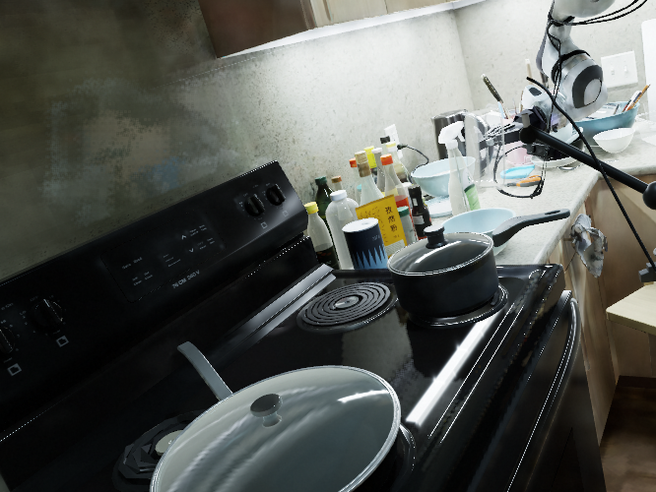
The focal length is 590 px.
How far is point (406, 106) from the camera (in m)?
2.060
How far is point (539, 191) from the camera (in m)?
1.481
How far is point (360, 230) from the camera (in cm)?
133.9
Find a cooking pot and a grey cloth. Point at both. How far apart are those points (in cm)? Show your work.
Cooking pot: pixel (452, 288), depth ≈ 97.3 cm
Grey cloth: pixel (596, 256), depth ≈ 159.5 cm
Difference across the image ≈ 47.1 cm
Depth difference = 159.5 − 97.3 = 62.2 cm
Distance = √(difference across the image² + depth difference²) = √(47.1² + 62.2²) = 78.0 cm
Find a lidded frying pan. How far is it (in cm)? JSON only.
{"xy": [282, 438], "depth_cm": 65.2}
